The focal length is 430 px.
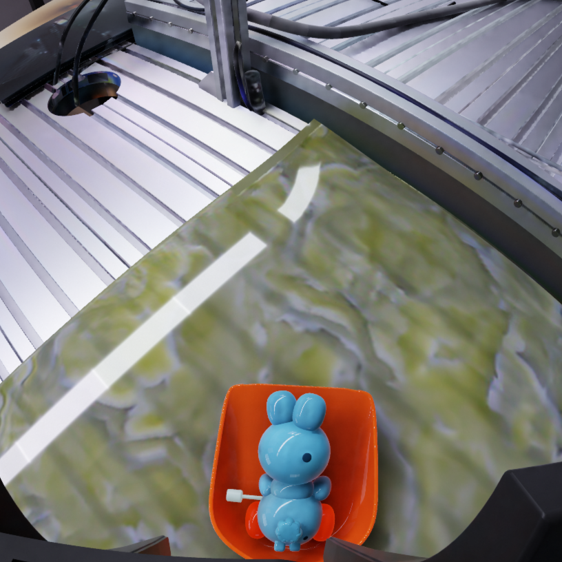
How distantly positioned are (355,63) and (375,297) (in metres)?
0.229

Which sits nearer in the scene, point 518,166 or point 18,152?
point 518,166

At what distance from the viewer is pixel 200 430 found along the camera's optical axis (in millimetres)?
276

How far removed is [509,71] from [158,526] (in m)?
0.582

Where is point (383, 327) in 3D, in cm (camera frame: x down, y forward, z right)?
(3.4, 31.8, 7.8)

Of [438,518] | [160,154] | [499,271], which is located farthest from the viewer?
[160,154]

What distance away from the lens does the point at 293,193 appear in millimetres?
384

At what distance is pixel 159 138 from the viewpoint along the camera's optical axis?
43.0cm

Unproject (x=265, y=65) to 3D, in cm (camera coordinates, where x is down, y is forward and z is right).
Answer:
(-22.9, 42.0, -1.3)

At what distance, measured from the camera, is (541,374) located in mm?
299

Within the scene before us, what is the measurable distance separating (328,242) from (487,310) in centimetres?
14.3

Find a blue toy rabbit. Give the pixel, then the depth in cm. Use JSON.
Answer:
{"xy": [294, 431], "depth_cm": 21.6}

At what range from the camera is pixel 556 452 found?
0.267m

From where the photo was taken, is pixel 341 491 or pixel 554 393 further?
pixel 554 393

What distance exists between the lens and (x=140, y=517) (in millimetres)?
244

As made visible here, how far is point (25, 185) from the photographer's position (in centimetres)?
40.4

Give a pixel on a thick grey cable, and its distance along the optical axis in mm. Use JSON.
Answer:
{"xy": [395, 21], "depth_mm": 453}

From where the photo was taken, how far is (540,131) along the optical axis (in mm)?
378

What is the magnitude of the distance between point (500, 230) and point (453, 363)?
0.447 feet
